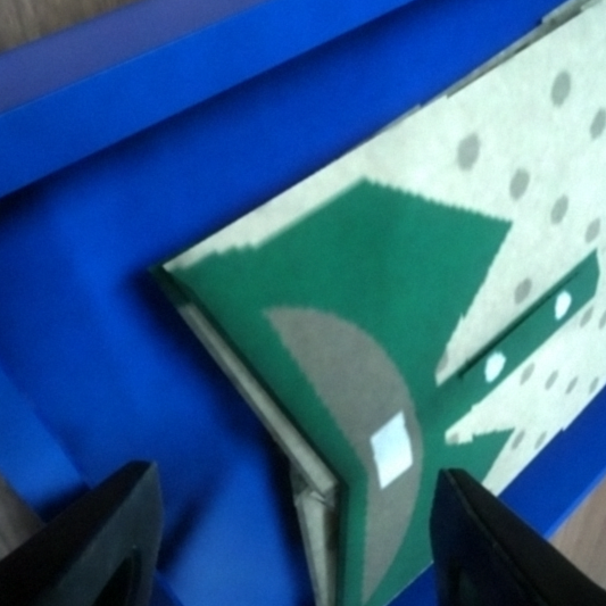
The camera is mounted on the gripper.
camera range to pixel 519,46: 16.7 cm.
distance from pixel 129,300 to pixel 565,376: 17.4 cm.
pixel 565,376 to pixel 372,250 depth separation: 9.5 cm.
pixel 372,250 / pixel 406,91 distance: 4.6 cm.
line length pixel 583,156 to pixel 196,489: 14.3 cm.
